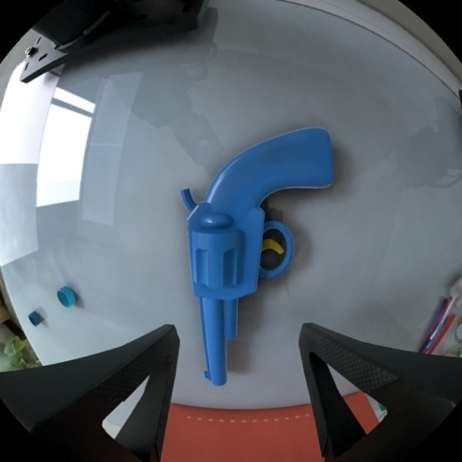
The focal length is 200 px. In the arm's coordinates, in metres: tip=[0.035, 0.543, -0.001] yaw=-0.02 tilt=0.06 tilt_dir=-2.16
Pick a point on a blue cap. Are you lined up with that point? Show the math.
Blue cap: at (64, 292)
Spot straight below the gripper: (239, 286)
Gap right in the picture ≈ -0.163 m
Gap up in the picture ≈ -0.020 m
Picture right, in the arm's axes = (cos(yaw), sin(yaw)) = (cos(-0.02), sin(-0.02)) = (1.000, -0.020)
Picture up, in the arm's axes = (-sin(yaw), cos(yaw)) = (0.020, 1.000)
Move = gap right * picture right + gap up * picture up = -0.163 * (1.000, -0.020) + (-0.020) * (0.020, 1.000) = (-0.163, -0.017) m
Target = tip + move = (0.035, 0.543) + (-0.163, -0.017) = (-0.128, 0.526) m
Length of the move = sqrt((-0.163)^2 + (-0.017)^2) = 0.164 m
Lined up (within 0.02 m)? 0.164 >= 0.02, so no
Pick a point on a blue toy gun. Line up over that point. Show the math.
Blue toy gun: at (231, 251)
Spot straight below the gripper: (239, 286)
Gap right in the picture ≈ -0.005 m
Gap up in the picture ≈ 0.034 m
Picture right, in the arm's axes = (cos(yaw), sin(yaw)) = (cos(-0.02), sin(-0.02)) = (1.000, -0.020)
Picture up, in the arm's axes = (-sin(yaw), cos(yaw)) = (0.020, 1.000)
Move = gap right * picture right + gap up * picture up = -0.005 * (1.000, -0.020) + 0.034 * (0.020, 1.000) = (-0.004, 0.034) m
Target = tip + move = (0.035, 0.543) + (-0.004, 0.034) = (0.031, 0.577) m
Length of the move = sqrt((-0.004)^2 + 0.034^2) = 0.034 m
Lined up before the move (within 0.02 m)? 0.034 >= 0.02, so no
